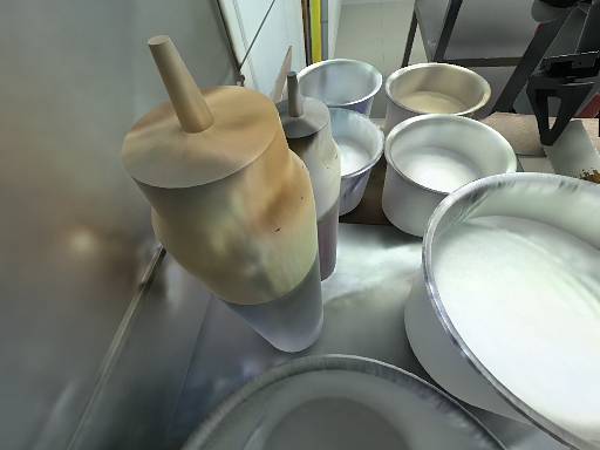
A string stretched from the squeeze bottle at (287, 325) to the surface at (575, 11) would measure one hundred six centimetres.
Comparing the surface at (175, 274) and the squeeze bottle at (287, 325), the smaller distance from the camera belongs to the squeeze bottle at (287, 325).
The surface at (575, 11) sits sixty-five centimetres from the camera.
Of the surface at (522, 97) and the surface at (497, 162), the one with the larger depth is the surface at (522, 97).
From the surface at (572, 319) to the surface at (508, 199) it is nine centimetres.
